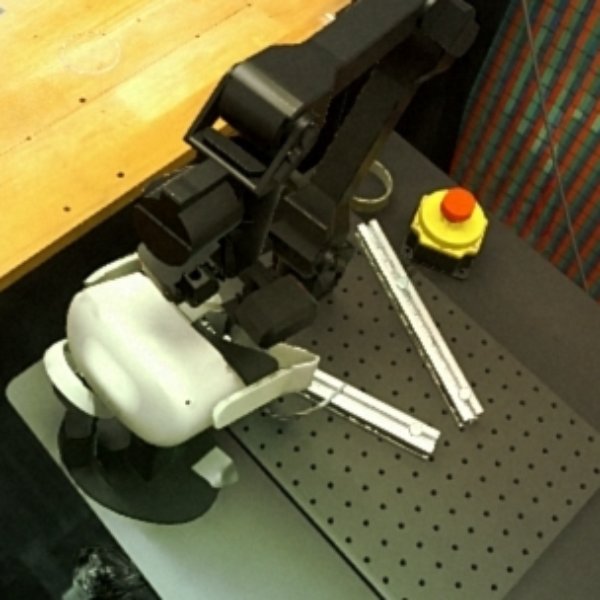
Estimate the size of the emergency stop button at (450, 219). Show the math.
True size ≈ 10.7 cm
Opposite edges: (431, 268), (463, 189)
Apparent size = √((463 − 431)² + (268 − 189)²) = 85 px
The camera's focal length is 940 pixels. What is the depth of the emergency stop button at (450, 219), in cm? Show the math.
Depth = focal length × true size / apparent size = 940 × 10.7 / 85 = 118.3 cm
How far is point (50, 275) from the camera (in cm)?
205.0
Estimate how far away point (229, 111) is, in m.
0.690
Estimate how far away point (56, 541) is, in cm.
172.2
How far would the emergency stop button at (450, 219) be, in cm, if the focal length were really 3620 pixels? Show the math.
Depth = focal length × true size / apparent size = 3620 × 10.7 / 85 = 455.7 cm
